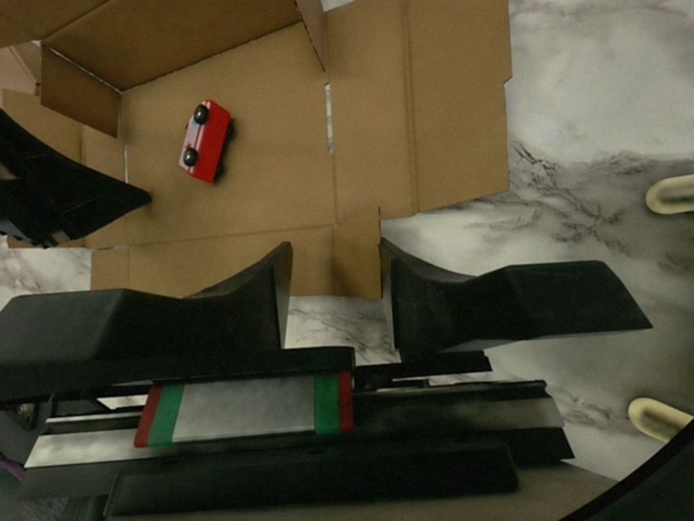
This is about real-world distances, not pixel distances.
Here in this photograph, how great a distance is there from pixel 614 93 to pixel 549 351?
16.6 centimetres

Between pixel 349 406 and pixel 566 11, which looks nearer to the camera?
pixel 349 406

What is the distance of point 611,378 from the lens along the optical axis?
13.6cm

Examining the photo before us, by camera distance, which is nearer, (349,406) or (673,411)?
(349,406)

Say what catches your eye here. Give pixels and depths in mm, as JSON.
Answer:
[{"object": "red toy car", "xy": [209, 119], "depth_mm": 190}]

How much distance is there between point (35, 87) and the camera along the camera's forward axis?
0.255 meters

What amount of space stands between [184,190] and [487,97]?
0.275 m

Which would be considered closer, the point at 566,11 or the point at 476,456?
the point at 476,456

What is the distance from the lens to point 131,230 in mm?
255

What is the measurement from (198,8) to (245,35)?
0.035m

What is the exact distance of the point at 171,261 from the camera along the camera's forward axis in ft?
0.773

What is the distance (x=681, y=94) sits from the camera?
12.7 cm

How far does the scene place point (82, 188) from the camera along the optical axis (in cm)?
19.1

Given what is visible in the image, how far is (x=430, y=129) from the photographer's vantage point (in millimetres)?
154

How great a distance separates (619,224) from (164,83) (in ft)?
1.370

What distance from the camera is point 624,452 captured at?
135 mm

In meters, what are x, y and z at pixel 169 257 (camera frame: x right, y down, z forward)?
(-0.191, -0.003, 0.236)

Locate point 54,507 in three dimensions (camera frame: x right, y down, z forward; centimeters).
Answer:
(-40.3, 34.1, 30.2)
